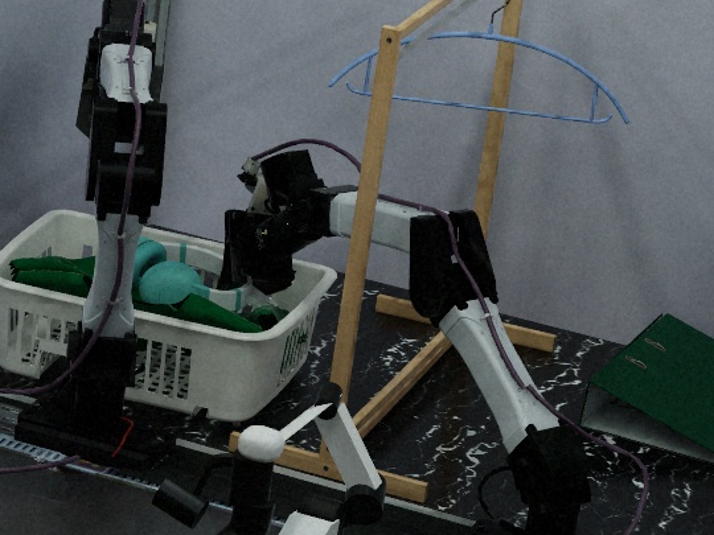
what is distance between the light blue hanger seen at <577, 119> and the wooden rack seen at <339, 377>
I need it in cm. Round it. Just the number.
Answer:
60
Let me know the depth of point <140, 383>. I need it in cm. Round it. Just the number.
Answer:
409
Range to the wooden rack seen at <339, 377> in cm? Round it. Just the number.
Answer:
386
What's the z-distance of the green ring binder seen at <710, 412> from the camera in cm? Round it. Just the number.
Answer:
419
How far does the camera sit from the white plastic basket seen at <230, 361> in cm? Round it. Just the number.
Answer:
396
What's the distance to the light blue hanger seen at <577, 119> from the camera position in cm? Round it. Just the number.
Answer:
423
